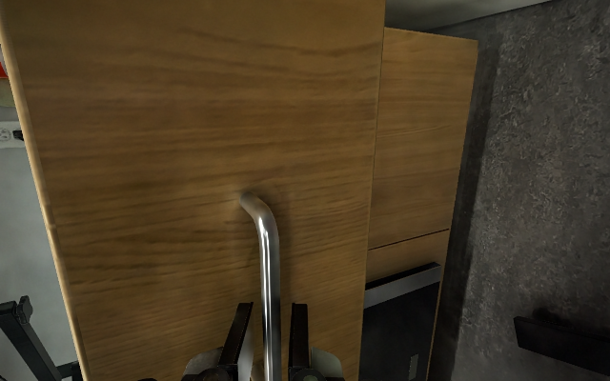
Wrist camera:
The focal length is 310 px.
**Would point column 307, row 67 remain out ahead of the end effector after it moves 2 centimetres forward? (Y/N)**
Y

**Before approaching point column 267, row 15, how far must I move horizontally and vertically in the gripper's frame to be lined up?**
0.1 centimetres to the left, 13.2 centimetres up

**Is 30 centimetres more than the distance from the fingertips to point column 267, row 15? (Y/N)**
Y

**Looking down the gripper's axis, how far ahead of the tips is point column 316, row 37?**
3.3 centimetres

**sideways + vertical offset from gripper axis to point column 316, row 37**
2.0 centimetres to the right, 12.6 centimetres up

